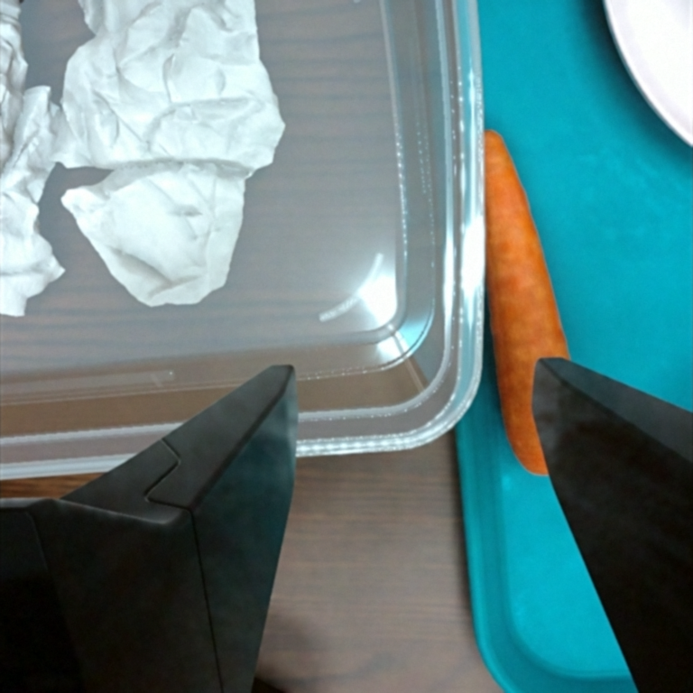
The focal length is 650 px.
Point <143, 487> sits 65 millimetres from the camera.
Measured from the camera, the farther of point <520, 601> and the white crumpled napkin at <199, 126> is point <520, 601>.
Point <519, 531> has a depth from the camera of 273 millimetres.
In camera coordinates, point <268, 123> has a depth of 225 millimetres.
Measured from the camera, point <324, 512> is 282 millimetres away.
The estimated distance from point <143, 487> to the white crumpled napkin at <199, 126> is 179 millimetres.
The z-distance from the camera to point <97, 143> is 229 millimetres.
